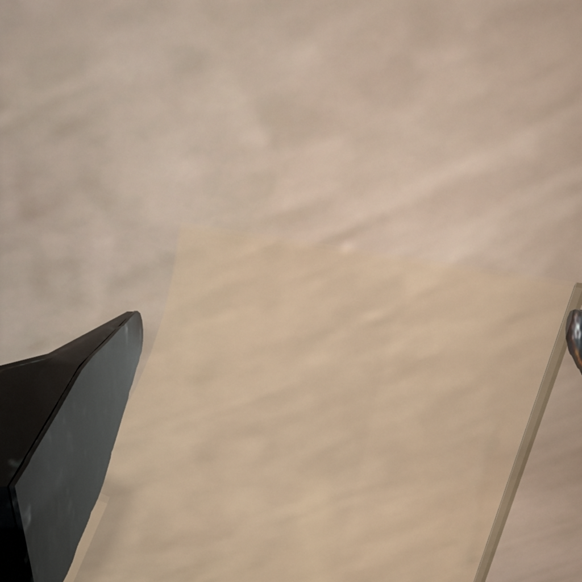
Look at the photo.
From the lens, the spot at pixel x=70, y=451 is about 0.089 meters away.
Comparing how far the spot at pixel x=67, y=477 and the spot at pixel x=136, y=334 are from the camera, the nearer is the spot at pixel x=67, y=477.
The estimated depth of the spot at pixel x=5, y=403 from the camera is 0.087 meters.
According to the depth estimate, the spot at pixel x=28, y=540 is 0.075 meters from the camera.
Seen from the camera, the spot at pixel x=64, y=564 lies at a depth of 0.087 meters.
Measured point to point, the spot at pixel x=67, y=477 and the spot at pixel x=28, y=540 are 0.013 meters apart.
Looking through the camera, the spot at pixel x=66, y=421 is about 0.088 meters away.
